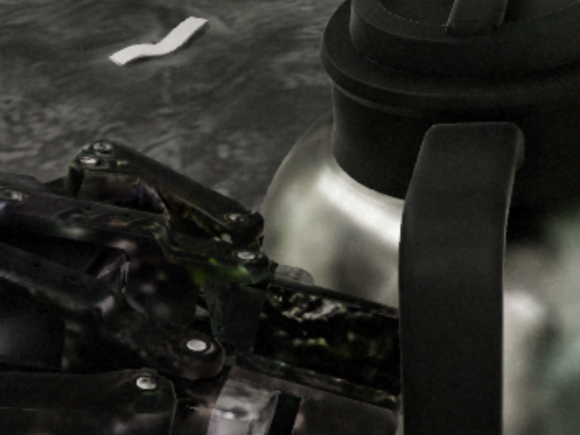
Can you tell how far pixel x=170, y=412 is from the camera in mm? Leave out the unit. 232
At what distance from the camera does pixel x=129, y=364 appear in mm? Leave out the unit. 252
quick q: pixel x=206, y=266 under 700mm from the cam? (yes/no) Yes
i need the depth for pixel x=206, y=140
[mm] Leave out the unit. 680
